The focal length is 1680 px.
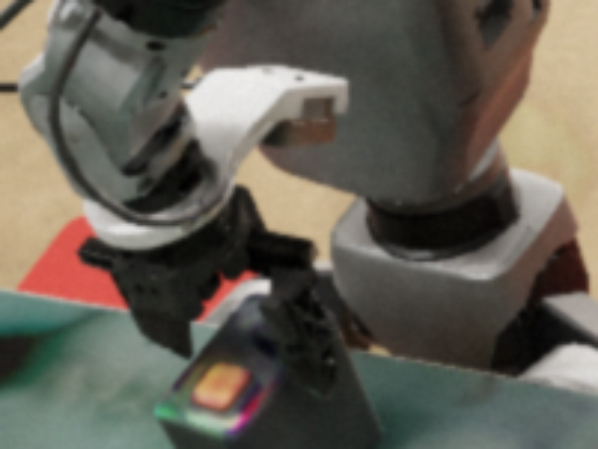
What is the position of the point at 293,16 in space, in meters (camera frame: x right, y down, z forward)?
(-0.003, -0.102, 0.823)

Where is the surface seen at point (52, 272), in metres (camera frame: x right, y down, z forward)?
(-0.223, 0.043, 1.523)

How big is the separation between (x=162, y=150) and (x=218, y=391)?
143mm

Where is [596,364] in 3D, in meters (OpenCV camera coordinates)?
(0.169, 0.079, 0.949)

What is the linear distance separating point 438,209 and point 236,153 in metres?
0.25

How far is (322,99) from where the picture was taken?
77.7 centimetres

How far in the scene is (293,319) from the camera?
2.424 ft

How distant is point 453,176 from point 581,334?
13.8cm

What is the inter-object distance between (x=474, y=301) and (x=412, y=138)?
13.9 centimetres

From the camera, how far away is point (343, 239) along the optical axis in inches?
40.07

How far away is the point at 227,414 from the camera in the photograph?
78.5cm

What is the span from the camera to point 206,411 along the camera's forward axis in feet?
2.60

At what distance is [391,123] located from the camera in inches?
34.03

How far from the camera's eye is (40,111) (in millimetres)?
685

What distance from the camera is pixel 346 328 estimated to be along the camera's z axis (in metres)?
1.10

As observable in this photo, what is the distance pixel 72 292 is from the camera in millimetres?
1491
